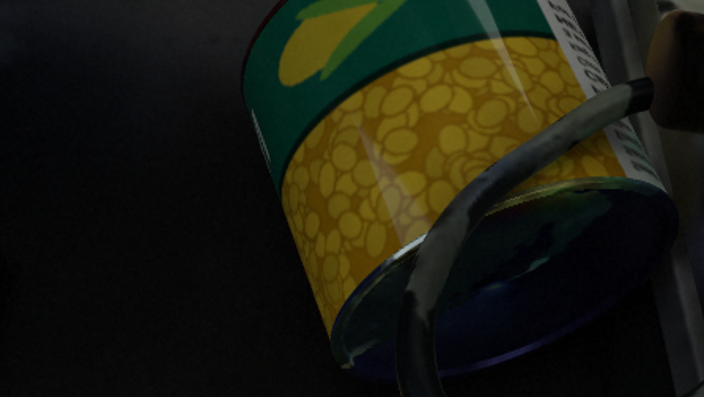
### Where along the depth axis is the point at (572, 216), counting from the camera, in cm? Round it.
20 centimetres

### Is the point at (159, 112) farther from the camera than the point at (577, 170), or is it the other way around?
the point at (159, 112)

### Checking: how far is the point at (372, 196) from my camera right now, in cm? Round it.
19 centimetres

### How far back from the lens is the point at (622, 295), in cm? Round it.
23 centimetres

